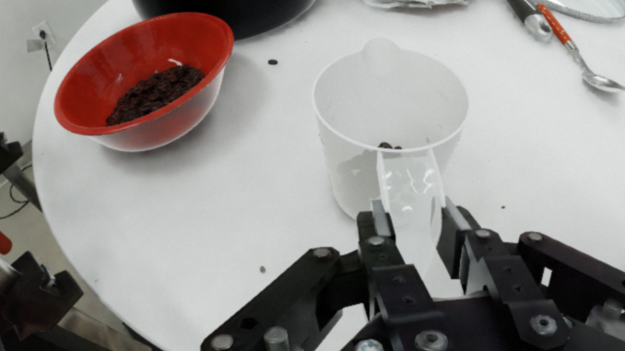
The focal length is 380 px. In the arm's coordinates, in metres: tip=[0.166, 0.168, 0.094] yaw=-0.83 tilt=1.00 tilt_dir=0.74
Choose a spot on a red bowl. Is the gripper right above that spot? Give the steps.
Red bowl: pixel (158, 35)
Where the gripper would land: (394, 271)
Offset right in the image ≈ -0.200 m
Offset up in the image ≈ 0.224 m
Image right, in the arm's axes = (cos(yaw), sin(yaw)) = (cos(-0.83), sin(-0.83)) = (0.675, -0.738)
Image up, in the arm's axes = (-sin(yaw), cos(yaw)) = (0.738, 0.675)
Move = offset right × image right + offset up × image up = -0.200 × (0.675, -0.738) + 0.224 × (0.738, 0.675) = (0.030, 0.299) m
Target = tip + move = (0.166, 0.168) + (0.030, 0.299) = (0.196, 0.467) m
Distance to move = √(0.030² + 0.299²) = 0.301 m
Lined up (within 0.02 m)? 0.301 ≥ 0.02, so no
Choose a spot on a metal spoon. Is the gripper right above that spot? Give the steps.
Metal spoon: pixel (587, 75)
Where the gripper would land: (394, 271)
Offset right in the image ≈ 0.238 m
Offset up in the image ≈ 0.193 m
Image right, in the arm's axes = (cos(yaw), sin(yaw)) = (cos(-0.83), sin(-0.83)) = (0.675, -0.738)
Image up, in the arm's axes = (-sin(yaw), cos(yaw)) = (0.738, 0.675)
Move = offset right × image right + offset up × image up = 0.238 × (0.675, -0.738) + 0.193 × (0.738, 0.675) = (0.303, -0.045) m
Target = tip + move = (0.166, 0.168) + (0.303, -0.045) = (0.469, 0.123) m
Distance to move = √(0.303² + (-0.045)²) = 0.306 m
Lined up (within 0.02 m)? 0.306 ≥ 0.02, so no
